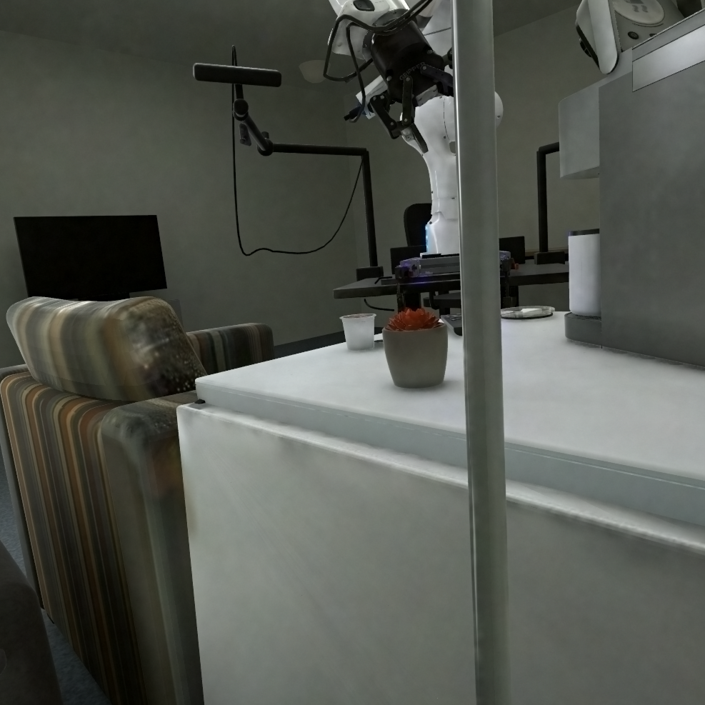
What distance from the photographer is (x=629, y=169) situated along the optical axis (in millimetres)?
526

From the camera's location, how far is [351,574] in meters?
0.444

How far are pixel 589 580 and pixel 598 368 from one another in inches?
10.40

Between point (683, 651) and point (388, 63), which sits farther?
point (388, 63)

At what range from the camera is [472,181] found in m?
0.206

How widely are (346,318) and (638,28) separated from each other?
0.440 m

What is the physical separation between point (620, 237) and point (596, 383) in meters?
0.176

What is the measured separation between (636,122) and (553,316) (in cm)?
41.4

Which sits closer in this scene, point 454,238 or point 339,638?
point 339,638

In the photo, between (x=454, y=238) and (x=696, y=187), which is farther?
(x=454, y=238)

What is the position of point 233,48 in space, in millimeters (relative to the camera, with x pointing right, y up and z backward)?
(-240, 615, -1097)

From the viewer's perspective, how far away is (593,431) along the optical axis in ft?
1.158

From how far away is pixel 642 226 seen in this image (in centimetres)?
52.0

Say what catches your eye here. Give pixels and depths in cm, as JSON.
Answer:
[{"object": "coffee pod", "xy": [356, 323], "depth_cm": 71.6}, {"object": "succulent", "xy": [428, 339], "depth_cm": 48.6}]

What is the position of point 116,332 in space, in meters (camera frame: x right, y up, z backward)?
(-0.328, 0.028, -0.755)

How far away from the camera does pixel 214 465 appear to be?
57.8 cm

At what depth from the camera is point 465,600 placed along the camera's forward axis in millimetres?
365

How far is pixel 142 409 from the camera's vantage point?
688 millimetres
